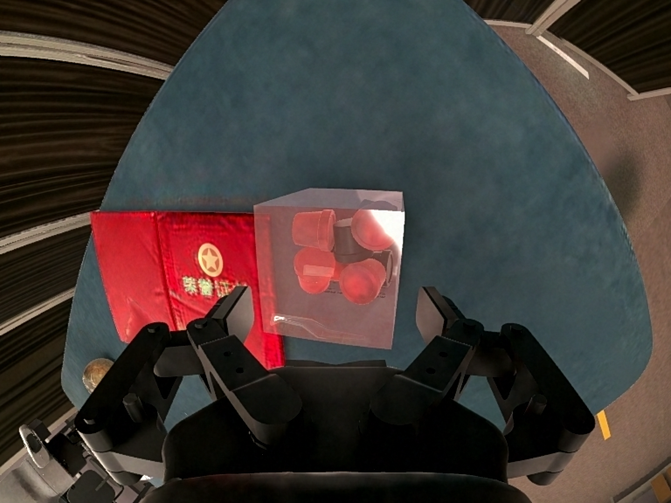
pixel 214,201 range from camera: 28.5 centimetres.
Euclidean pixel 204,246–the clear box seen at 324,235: 19.5 centimetres.
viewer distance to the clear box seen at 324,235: 15.6 centimetres.
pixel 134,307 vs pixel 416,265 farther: Pixel 134,307.
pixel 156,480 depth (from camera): 64.9 centimetres.
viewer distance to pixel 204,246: 29.6 centimetres.
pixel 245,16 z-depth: 22.0 centimetres.
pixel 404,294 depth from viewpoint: 27.1 centimetres.
